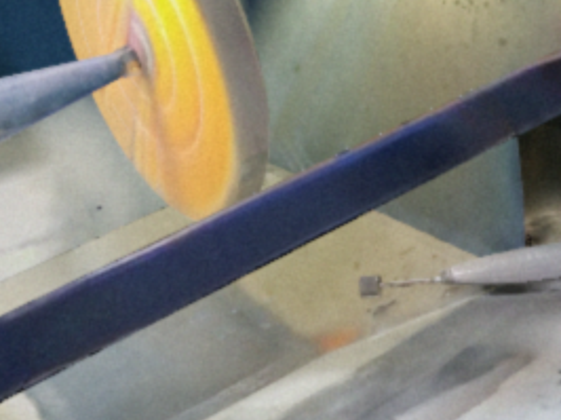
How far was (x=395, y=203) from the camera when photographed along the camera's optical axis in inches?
28.42

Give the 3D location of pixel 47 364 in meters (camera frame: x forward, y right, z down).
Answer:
(0.349, -0.078, 0.051)

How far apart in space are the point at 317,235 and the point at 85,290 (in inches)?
3.57

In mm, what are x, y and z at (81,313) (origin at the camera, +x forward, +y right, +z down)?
(356, -67, 35)

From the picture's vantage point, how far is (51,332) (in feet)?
1.151

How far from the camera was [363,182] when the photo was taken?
1.336 feet

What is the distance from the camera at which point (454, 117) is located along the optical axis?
0.429 m

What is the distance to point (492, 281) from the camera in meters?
0.614

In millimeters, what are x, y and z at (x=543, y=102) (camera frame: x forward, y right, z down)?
(448, 112, -46)

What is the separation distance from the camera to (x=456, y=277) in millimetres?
618

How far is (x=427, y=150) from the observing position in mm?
421

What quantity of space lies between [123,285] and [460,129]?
15.5 cm

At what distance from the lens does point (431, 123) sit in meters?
0.424

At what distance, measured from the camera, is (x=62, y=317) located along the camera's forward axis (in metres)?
0.353
